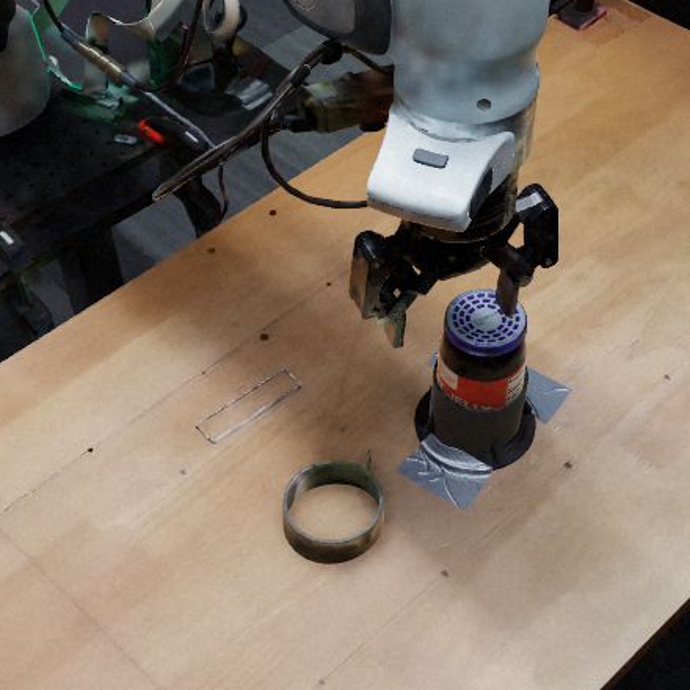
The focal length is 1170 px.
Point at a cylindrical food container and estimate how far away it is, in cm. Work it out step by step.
Position in the image: (455, 370)
Endpoints: (437, 368), (523, 376)
Apparent size = sqrt((523 - 437)^2 + (376 - 368)^2) = 86 px
True size: about 6.9 cm
Distance = focal length * true size / apparent size = 1170 * 6.9 / 86 = 93.9 cm
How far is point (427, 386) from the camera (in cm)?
106.1
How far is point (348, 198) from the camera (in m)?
1.222
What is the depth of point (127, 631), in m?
0.916
